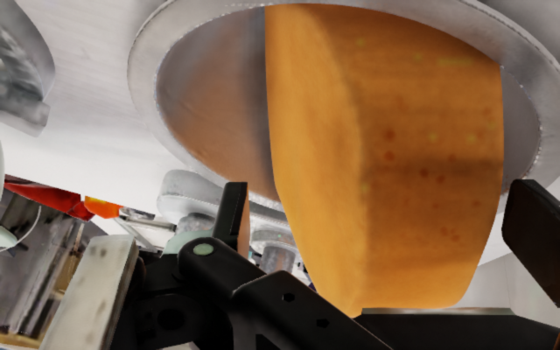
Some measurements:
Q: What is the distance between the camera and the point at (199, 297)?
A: 4.4 inches.
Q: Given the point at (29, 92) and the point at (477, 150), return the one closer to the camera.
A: The point at (477, 150).
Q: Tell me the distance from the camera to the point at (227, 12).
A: 5.6 inches.
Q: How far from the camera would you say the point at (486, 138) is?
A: 5.3 inches.
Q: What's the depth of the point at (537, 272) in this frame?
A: 5.6 inches.
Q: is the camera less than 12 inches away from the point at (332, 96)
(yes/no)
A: Yes.
